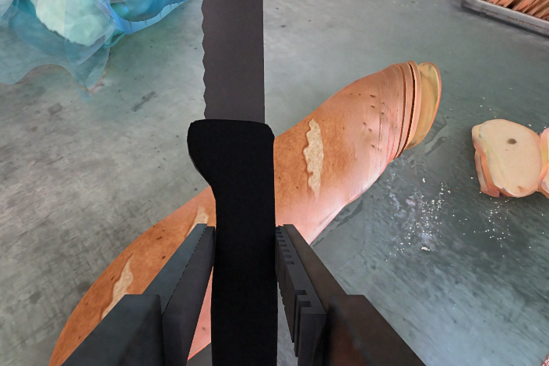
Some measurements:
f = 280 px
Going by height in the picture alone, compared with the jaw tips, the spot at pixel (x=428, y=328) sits lower.
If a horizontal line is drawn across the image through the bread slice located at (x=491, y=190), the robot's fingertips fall below it.
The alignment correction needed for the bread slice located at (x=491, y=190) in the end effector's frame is 27.8 cm to the right and 1.5 cm down.
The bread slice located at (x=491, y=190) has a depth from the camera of 31.2 cm.
